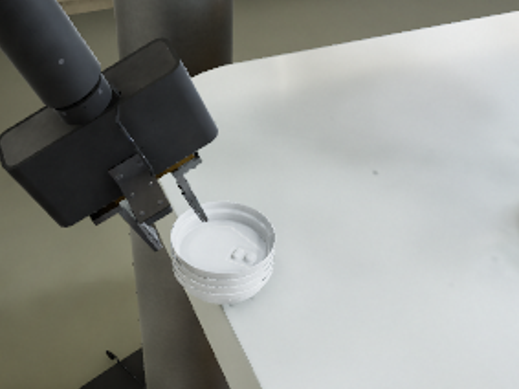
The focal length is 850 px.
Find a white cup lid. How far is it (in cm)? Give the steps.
Position in the image: (224, 246)
Opposite edges: (170, 241), (275, 241)
Size in pixels = 275 - 170 = 105 px
Actual size ≈ 9.3 cm
Distance from the camera = focal length × actual size / size in pixels = 850 × 9.3 / 105 = 75.3 cm
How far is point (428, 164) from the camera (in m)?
0.91
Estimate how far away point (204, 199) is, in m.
0.86
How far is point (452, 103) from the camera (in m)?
0.99
